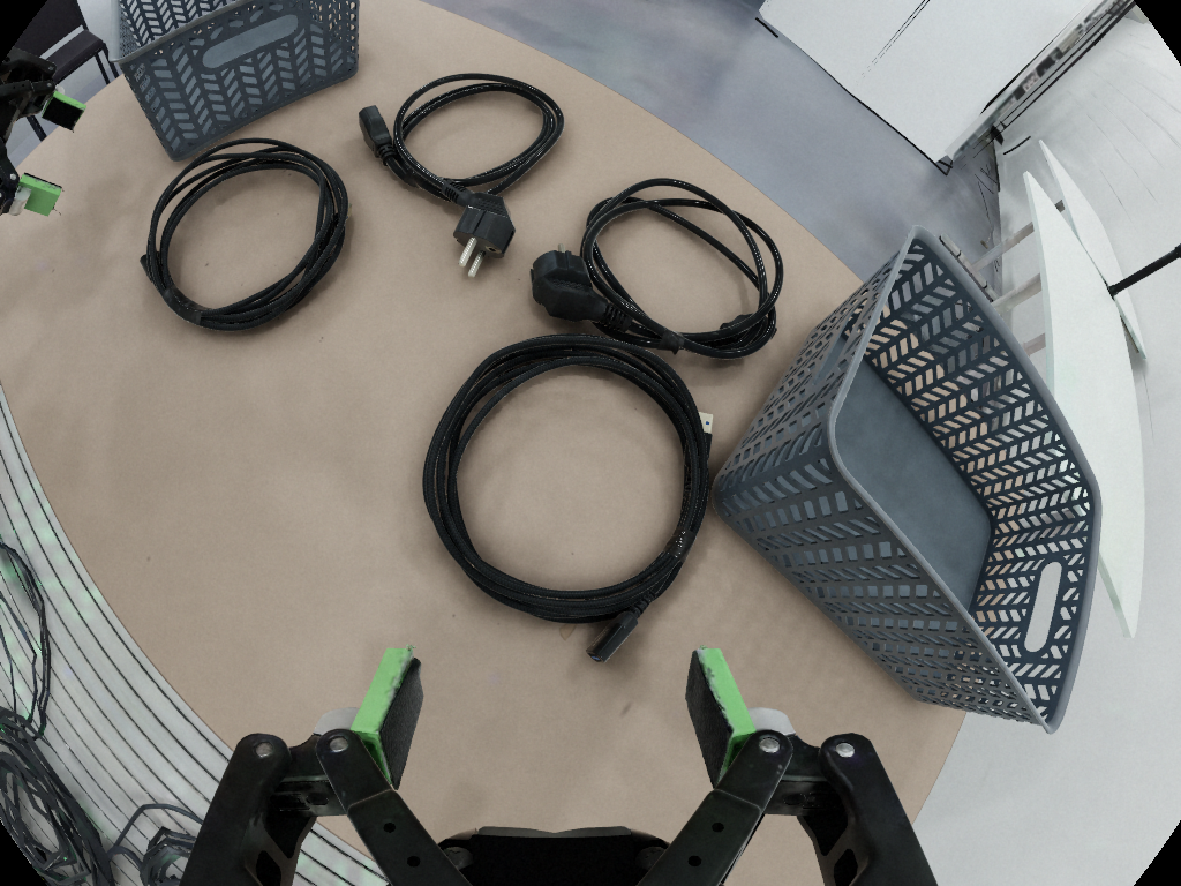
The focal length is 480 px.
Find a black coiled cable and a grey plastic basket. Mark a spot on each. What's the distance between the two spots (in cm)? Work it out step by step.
Black coiled cable: at (451, 538), depth ≈ 23.8 cm
Grey plastic basket: at (270, 38), depth ≈ 32.0 cm
Difference across the image ≈ 58.2 cm
Depth difference = 32.0 - 23.8 = 8.2 cm
Total distance = √(difference across the image² + depth difference²) = √(58.2² + 8.2²) = 58.8 cm
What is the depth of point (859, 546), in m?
0.21
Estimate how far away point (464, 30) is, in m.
0.39
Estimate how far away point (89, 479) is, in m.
0.20
